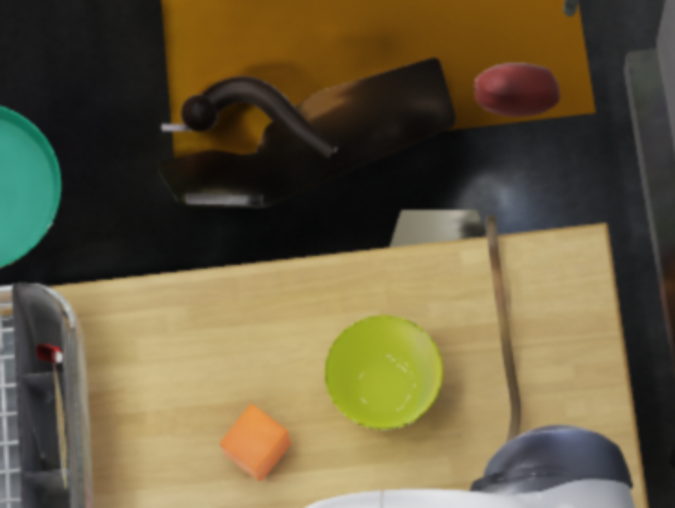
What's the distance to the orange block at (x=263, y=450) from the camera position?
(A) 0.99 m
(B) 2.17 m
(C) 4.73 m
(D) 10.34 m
B
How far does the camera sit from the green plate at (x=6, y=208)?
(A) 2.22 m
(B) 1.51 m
A
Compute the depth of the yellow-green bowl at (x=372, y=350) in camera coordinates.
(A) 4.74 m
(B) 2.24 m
B
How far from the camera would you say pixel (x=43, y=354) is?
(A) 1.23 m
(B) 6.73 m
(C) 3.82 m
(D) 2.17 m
D
